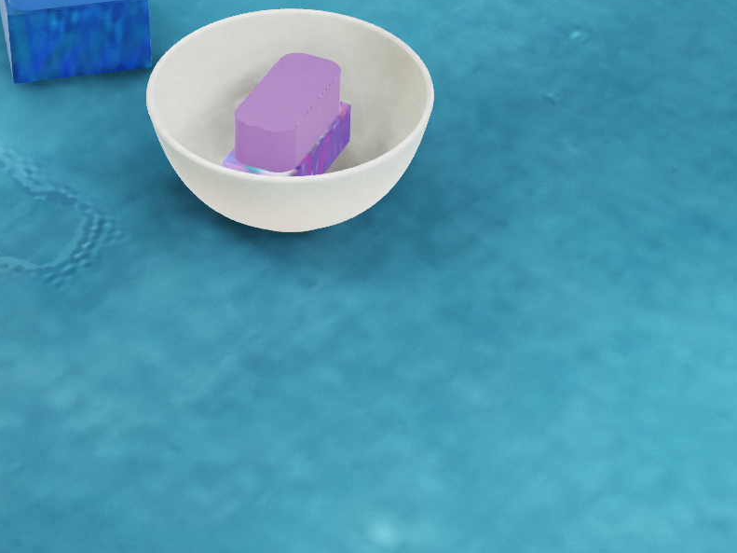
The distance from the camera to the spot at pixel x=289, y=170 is 107.3 cm.
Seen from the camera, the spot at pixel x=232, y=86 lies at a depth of 113.2 cm.
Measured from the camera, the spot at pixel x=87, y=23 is 116.2 cm away.
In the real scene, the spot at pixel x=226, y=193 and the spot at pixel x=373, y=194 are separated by 6.0 cm, point to point.
